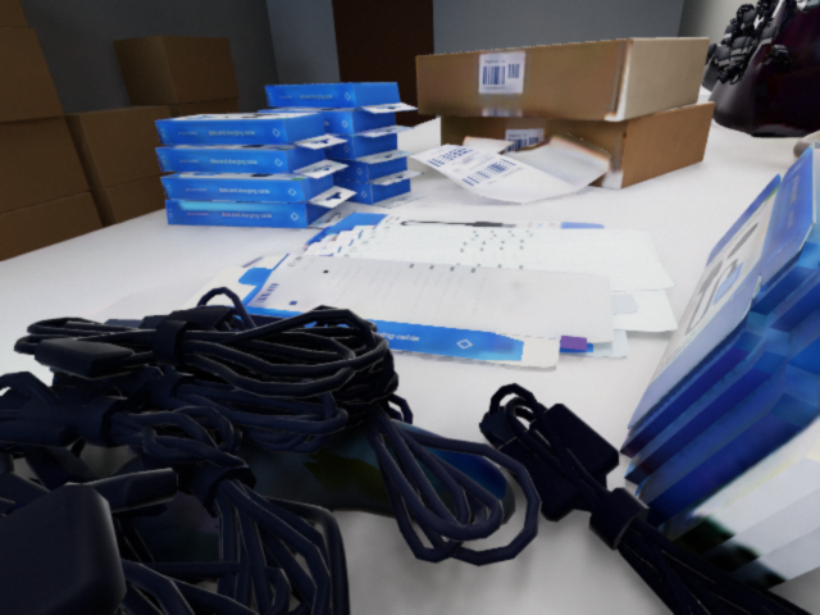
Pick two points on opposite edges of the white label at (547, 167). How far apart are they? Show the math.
Real span ≈ 18.0 cm
Endpoints: (439, 171), (608, 166)
Apparent span = √((608 - 439)² + (171 - 166)²) = 169 px
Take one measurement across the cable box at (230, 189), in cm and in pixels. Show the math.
Real span ≈ 18.3 cm
Endpoints: (162, 188), (353, 191)
Apparent span = √((353 - 162)² + (191 - 188)²) = 191 px
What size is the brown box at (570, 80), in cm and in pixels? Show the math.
Real span ≈ 33.0 cm
Endpoints: (416, 84), (701, 78)
Apparent span = √((701 - 416)² + (84 - 78)²) = 285 px
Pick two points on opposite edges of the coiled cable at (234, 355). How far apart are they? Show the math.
Real span ≈ 10.7 cm
Endpoints: (37, 361), (386, 351)
Apparent span = √((386 - 37)² + (361 - 351)²) = 349 px
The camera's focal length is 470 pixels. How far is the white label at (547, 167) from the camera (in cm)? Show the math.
Depth = focal length · real span / apparent span = 470 · 18.0 / 169 = 50.1 cm
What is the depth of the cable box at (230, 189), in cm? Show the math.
Depth = focal length · real span / apparent span = 470 · 18.3 / 191 = 45.0 cm
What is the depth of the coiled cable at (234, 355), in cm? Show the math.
Depth = focal length · real span / apparent span = 470 · 10.7 / 349 = 14.4 cm
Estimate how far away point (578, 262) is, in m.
0.29
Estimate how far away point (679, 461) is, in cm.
13.5
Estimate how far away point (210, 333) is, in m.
0.15
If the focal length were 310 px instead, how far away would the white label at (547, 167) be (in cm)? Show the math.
Depth = focal length · real span / apparent span = 310 · 18.0 / 169 = 33.0 cm
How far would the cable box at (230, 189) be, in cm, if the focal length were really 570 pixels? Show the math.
Depth = focal length · real span / apparent span = 570 · 18.3 / 191 = 54.6 cm
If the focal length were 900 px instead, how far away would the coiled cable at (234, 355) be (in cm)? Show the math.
Depth = focal length · real span / apparent span = 900 · 10.7 / 349 = 27.6 cm
